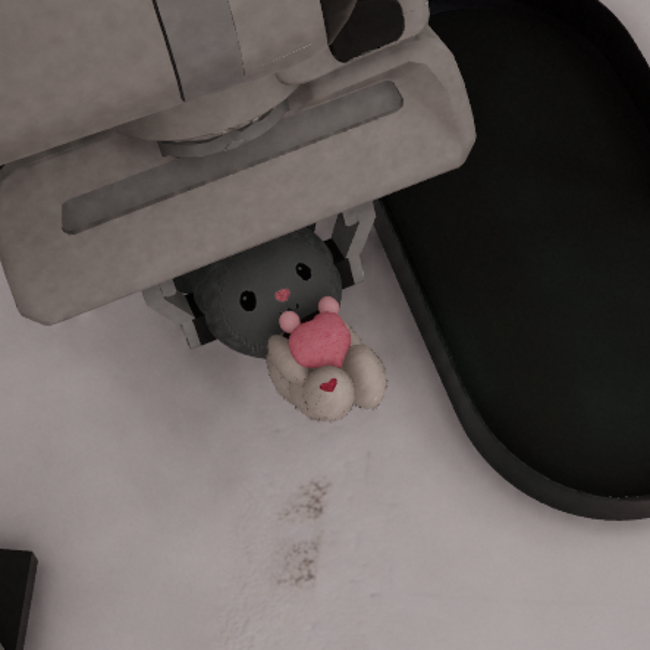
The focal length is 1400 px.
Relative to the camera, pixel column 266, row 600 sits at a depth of 24.2 in.
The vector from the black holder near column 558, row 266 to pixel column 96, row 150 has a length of 10.0 in.
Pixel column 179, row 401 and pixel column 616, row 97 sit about 10.8 in from each other.
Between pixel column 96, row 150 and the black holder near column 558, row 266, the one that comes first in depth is pixel column 96, row 150.
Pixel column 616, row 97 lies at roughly 28.3 in from the camera.
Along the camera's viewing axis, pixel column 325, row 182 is 22.3 in out.
